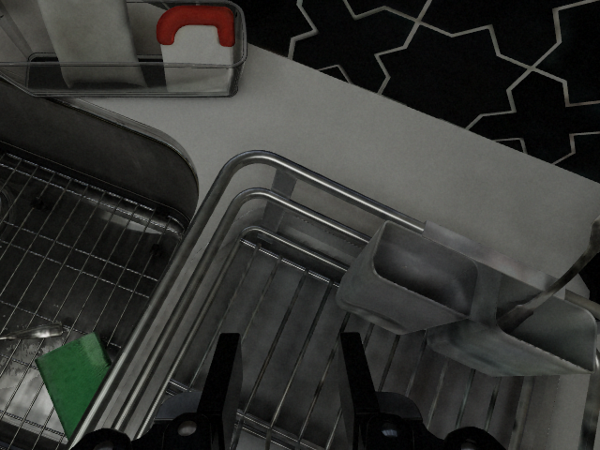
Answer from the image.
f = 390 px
> Is the utensil holder @ 414,285 more remote from the camera than the metal dish rack @ 107,388? Write 1 for yes and 0 for no.
1
> Give the depth of point 96,55 relative to the camera.
Estimated at 0.358 m.
> Estimate depth: point 428,340.
Point 428,340 sits about 0.320 m away.
> Between the metal dish rack @ 107,388 and point 96,55, how far is it?
Close to 0.303 m.
> which one closer to camera, point 428,284 or point 216,302?
I'd say point 428,284.
> Give me the range from the camera to point 286,185.
0.276 m, roughly.
> how far away is point 268,378 from the camera in this shot
Approximately 0.334 m.
